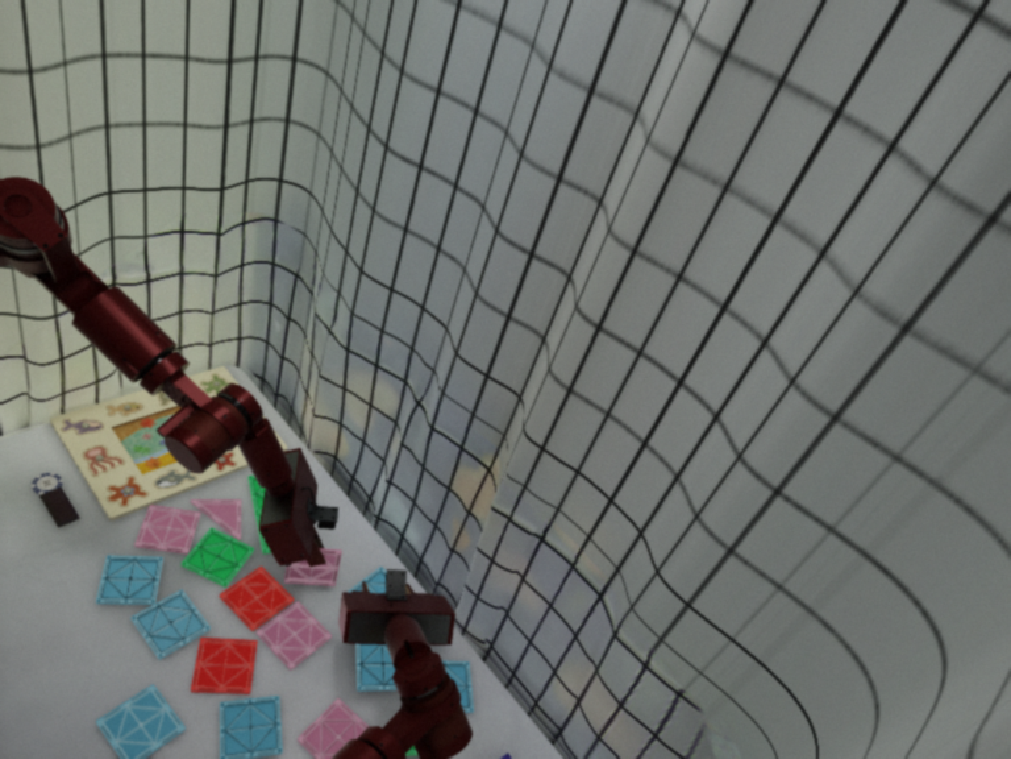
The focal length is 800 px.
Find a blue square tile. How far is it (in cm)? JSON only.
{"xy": [254, 731], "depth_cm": 100.9}
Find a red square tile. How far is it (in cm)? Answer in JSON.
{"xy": [270, 598], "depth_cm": 114.7}
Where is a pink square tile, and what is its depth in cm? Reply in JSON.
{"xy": [327, 569], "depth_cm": 116.1}
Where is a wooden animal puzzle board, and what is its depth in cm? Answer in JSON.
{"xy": [128, 436], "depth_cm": 128.4}
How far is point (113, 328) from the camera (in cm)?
89.6
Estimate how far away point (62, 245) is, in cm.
81.5
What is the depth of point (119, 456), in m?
1.246
